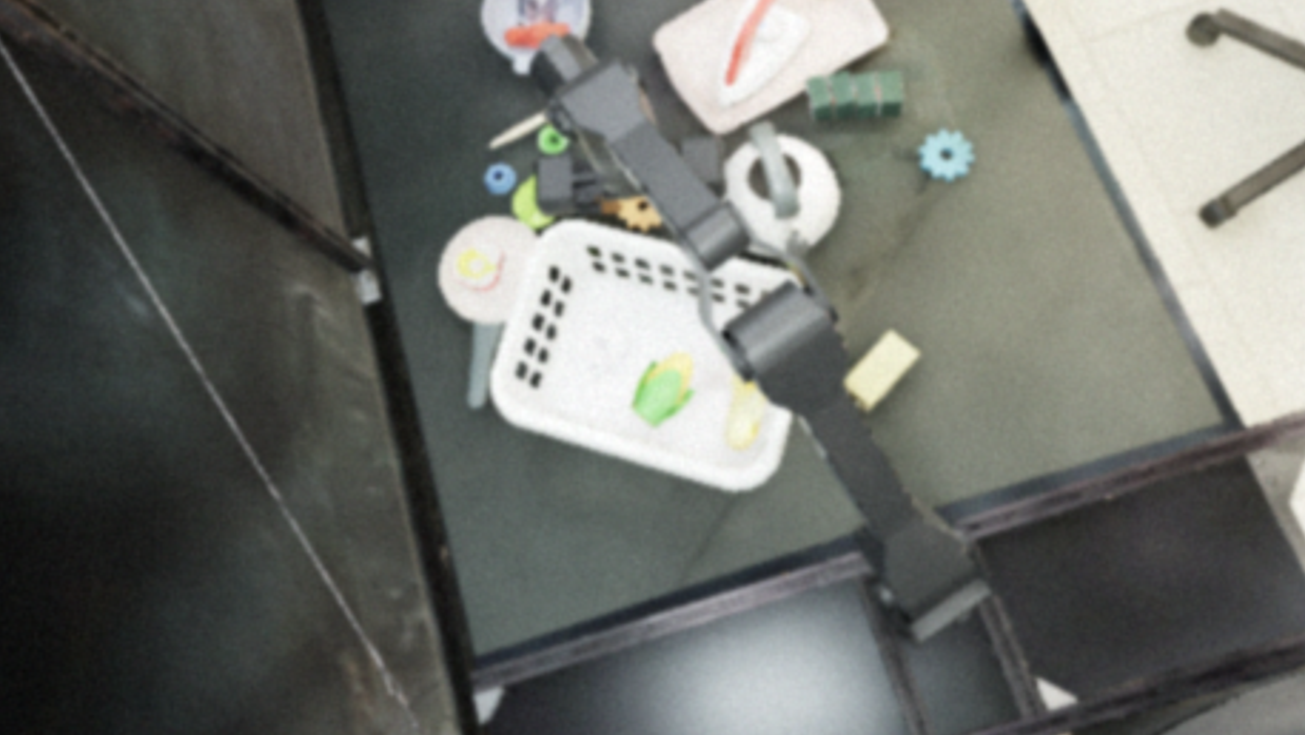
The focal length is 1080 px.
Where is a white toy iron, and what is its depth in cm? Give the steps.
Position in the image: (759, 27)
Edge pixels: (715, 83), (787, 11)
Size in pixels = √((787 - 715)² + (83 - 11)²) = 102 px
True size ≈ 10.7 cm
Distance from the camera = focal length · true size / size in pixels = 1080 · 10.7 / 102 = 113.3 cm
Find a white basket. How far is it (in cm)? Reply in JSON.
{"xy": [648, 311], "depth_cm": 111.2}
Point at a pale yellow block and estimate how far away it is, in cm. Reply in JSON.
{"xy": [890, 366], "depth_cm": 102.5}
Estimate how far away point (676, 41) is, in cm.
120.4
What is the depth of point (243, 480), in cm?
76.0
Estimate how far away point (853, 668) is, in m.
0.98
